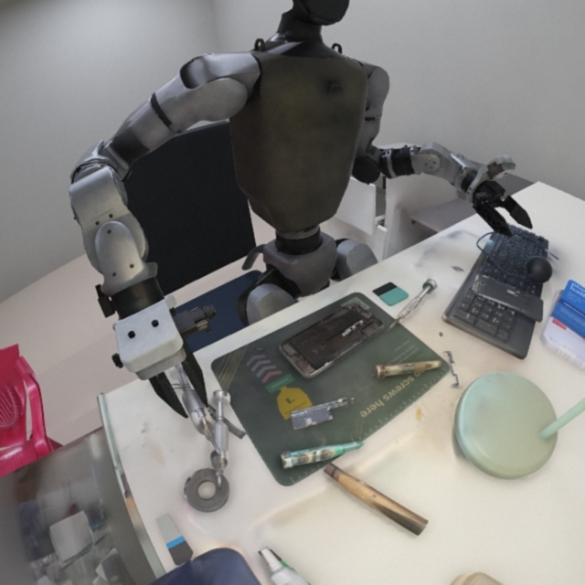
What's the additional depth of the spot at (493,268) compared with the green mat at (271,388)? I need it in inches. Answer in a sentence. The depth of the spot at (493,268) minus the depth of the green mat at (271,388) comes out to 4.5 inches.
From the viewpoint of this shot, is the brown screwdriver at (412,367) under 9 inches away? no
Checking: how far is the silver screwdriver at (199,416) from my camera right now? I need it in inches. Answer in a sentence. The estimated depth of the silver screwdriver at (199,416) from the camera is 10.4 inches.
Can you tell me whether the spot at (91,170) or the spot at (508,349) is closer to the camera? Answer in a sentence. In the comparison between the spot at (91,170) and the spot at (508,349), the closer to the camera is the spot at (91,170).
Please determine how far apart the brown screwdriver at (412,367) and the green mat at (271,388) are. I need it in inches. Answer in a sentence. Taking depth into account, the brown screwdriver at (412,367) and the green mat at (271,388) are 6.9 inches apart.
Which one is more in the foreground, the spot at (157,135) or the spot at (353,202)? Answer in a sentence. Comparing the spot at (157,135) and the spot at (353,202), the smaller distance from the camera belongs to the spot at (157,135).
